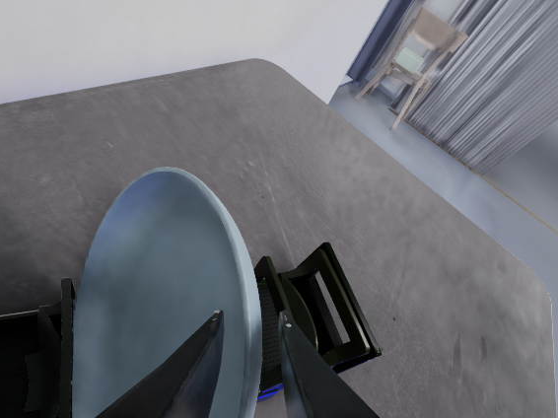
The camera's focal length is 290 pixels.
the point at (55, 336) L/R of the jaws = left
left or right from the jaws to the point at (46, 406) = left
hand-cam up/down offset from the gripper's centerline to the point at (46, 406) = down 4.1 inches
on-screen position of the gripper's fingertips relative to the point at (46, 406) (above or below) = above
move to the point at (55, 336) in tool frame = left 5.9 inches, down 2.8 inches and forward 2.8 inches
